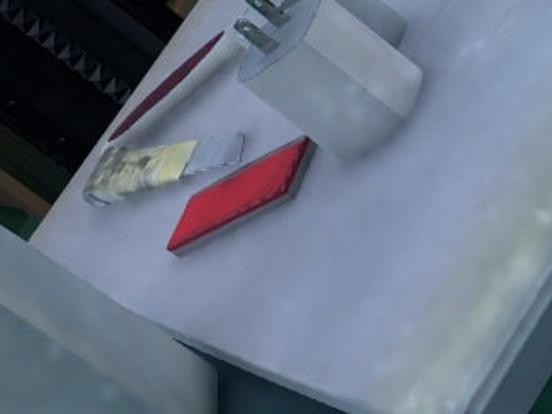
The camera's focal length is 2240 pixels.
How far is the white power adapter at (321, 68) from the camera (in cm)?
79.1
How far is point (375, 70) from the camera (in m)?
0.74
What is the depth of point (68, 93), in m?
1.47
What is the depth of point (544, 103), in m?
0.67
